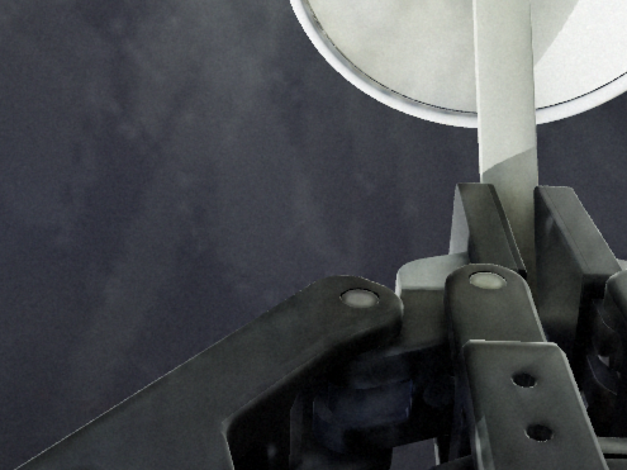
Prompt: How far is point column 546, row 147 from where the picture was taken? (in mm) Tell me briefly.
Response: About 352 mm.

Prompt: Point column 253, row 190 is how far from the camera? (in mm) Answer in a sentence.
Response: Point column 253, row 190 sits about 374 mm away.

Prompt: Quick check: how far is point column 295, row 91 from point column 332, row 330? (in mm) Answer in a sentence.
Response: I get 232 mm.

Prompt: Give the depth of point column 295, row 91 relative to the camera. (in mm) Tell me briefly.
Response: About 336 mm from the camera.

Prompt: For point column 332, row 330 and point column 196, row 316, which is farther from the camera? Tell me briefly.
Response: Looks like point column 196, row 316.

Prompt: what is distance of point column 243, row 347 to the camera
(in mm) Tell me briefly.
Response: Looks like 110 mm.

Prompt: How far is point column 155, row 61 from me, looking through this camera? (in mm) Tell me briefly.
Response: Maybe 328 mm.

